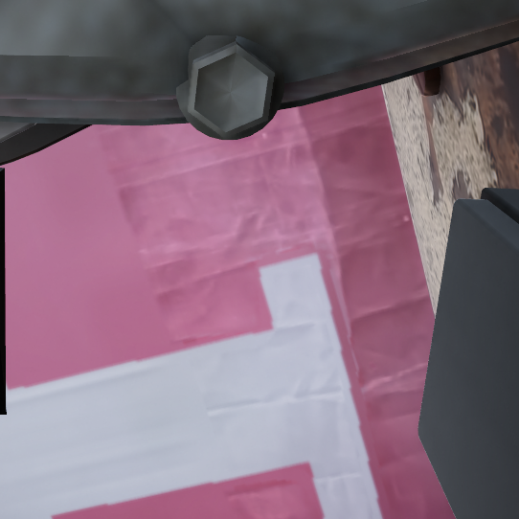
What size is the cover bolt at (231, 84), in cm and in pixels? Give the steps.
Real size: about 1.5 cm
Opposite edges: (213, 137), (248, 39)
Apparent size = sqrt((248 - 213)^2 + (137 - 39)^2) = 104 px
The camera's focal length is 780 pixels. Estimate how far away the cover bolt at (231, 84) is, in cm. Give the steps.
Distance = focal length * real size / apparent size = 780 * 1.5 / 104 = 11.2 cm
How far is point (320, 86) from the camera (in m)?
0.116
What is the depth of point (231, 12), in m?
0.106
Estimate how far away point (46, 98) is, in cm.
11.4
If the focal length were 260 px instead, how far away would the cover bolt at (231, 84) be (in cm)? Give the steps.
Distance = focal length * real size / apparent size = 260 * 1.5 / 104 = 3.8 cm
